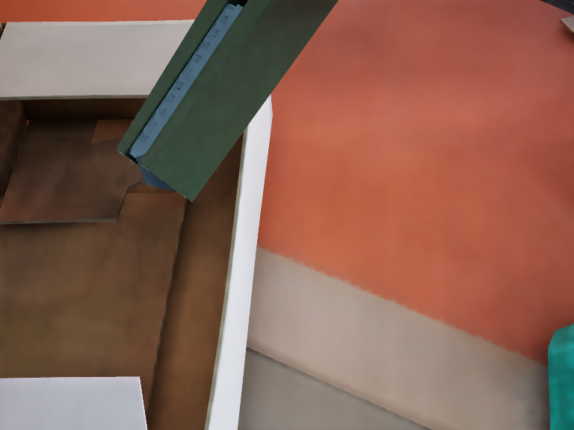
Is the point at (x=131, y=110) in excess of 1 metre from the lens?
nope
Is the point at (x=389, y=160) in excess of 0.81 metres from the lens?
nope
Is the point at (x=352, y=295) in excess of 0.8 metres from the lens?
nope
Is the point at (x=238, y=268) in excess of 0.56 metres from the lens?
nope
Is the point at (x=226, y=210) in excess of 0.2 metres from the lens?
yep
